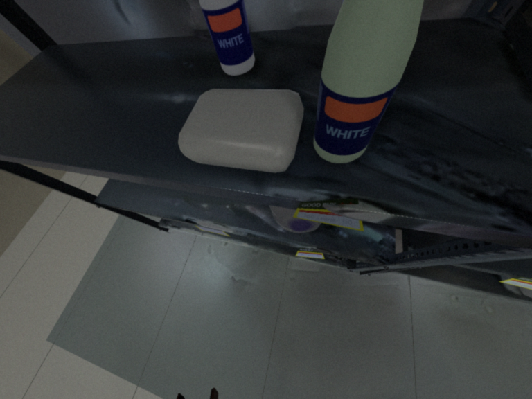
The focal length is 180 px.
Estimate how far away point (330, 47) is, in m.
0.144
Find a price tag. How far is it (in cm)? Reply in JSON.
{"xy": [304, 211], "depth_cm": 24.6}
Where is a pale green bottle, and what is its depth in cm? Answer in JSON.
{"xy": [355, 37], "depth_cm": 12.6}
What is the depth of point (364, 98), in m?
0.152
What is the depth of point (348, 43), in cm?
13.1
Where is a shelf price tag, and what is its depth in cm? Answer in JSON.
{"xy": [524, 285], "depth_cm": 48.6}
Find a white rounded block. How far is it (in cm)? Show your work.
Position in the image: (269, 117)
Endpoints: (187, 119), (299, 133)
Size in pixels = √((299 − 187)² + (133 − 119)²) = 113 px
Actual size ≈ 15.0 cm
Depth = focal length × actual size ÷ size in pixels = 180 × 15.0 ÷ 113 = 23.9 cm
